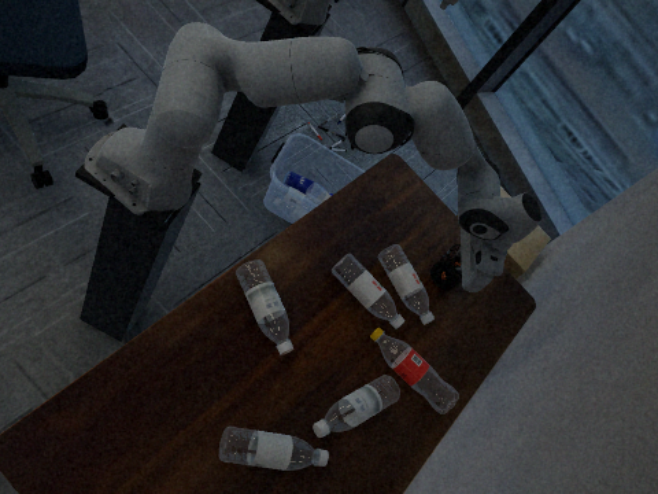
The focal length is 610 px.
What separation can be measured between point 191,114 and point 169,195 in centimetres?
33.0

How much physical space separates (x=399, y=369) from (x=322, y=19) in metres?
1.09

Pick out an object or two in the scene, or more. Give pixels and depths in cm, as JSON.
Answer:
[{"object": "red label bottle", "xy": [407, 364], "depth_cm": 136.1}, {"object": "water bottle", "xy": [368, 291], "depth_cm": 141.4}, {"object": "black mesh pen holder", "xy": [443, 284], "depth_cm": 158.8}]

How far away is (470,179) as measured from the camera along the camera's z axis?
1350 mm

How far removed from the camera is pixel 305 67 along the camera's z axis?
1018mm

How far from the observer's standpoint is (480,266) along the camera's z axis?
138.6cm

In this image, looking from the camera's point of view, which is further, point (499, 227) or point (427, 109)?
point (499, 227)

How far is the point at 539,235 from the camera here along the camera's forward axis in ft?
7.29

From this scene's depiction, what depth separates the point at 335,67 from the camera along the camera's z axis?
1.02 m

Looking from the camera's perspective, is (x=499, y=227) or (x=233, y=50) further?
(x=499, y=227)

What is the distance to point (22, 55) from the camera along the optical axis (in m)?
1.71

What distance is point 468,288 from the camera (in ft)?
4.73

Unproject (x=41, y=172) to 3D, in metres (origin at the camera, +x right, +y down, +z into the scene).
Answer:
(-0.925, -0.241, 2.050)

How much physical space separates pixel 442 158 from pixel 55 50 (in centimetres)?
120.6

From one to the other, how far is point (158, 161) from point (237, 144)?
3.657 feet

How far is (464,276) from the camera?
4.791 feet

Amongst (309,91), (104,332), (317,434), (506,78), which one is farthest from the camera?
(506,78)

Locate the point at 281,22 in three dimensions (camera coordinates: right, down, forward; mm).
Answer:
(-140, -672, 1854)
